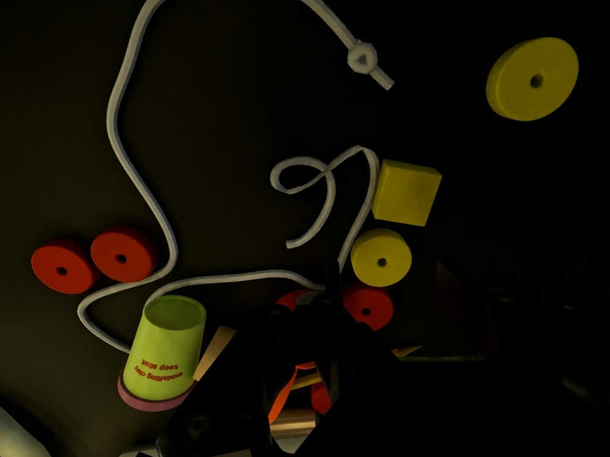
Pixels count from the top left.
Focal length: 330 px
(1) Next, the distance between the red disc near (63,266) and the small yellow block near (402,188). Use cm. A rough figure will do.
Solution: around 20 cm
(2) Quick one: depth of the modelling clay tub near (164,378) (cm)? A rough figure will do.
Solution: around 19 cm
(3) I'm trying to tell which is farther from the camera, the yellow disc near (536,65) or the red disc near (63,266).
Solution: the red disc
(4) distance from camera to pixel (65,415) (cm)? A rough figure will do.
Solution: around 27 cm
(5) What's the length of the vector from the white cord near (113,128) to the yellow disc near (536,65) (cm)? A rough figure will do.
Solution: around 20 cm
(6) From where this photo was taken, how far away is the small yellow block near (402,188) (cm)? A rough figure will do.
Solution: around 16 cm
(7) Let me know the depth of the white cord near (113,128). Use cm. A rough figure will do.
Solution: around 16 cm
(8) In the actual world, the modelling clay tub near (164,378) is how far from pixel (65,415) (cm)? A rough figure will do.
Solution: around 16 cm
